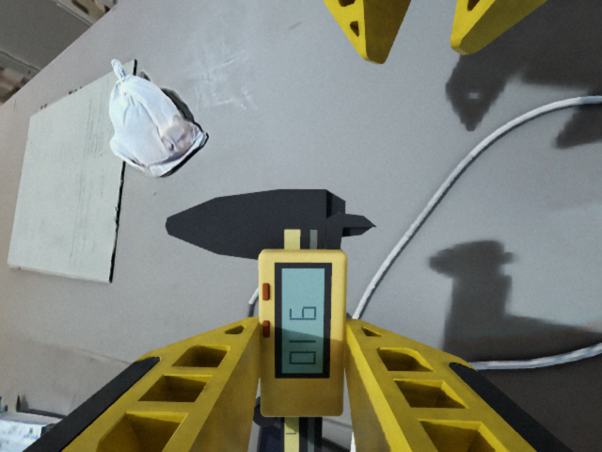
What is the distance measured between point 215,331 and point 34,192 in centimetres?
66.9

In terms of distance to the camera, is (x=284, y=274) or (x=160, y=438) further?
(x=284, y=274)

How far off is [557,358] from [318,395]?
15.2 cm

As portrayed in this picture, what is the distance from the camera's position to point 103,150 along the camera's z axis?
38.6 centimetres

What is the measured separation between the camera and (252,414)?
7.6 cm

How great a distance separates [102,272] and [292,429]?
0.384m

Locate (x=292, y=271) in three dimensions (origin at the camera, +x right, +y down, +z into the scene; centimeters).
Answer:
(-0.3, 1.5, 7.9)

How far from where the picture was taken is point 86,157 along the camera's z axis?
0.409 meters

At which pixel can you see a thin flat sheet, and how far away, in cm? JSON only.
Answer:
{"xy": [86, 191], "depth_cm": 39.7}

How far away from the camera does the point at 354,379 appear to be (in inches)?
2.88

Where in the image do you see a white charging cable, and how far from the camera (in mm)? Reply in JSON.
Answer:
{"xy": [398, 249], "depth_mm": 181}

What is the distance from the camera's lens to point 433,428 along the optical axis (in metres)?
0.043

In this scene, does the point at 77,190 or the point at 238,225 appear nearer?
the point at 238,225

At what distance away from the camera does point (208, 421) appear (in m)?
0.043

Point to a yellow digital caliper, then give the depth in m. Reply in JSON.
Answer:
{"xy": [304, 306], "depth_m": 0.080}

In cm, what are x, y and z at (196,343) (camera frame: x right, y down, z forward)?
(-2.9, 3.3, 6.8)

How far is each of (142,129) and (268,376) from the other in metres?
0.331

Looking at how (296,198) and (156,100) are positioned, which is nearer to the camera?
(296,198)

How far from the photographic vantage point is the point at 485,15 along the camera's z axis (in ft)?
0.251

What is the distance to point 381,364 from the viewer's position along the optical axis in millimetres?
58

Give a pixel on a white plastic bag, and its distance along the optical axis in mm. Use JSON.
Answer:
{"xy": [153, 113], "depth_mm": 295}
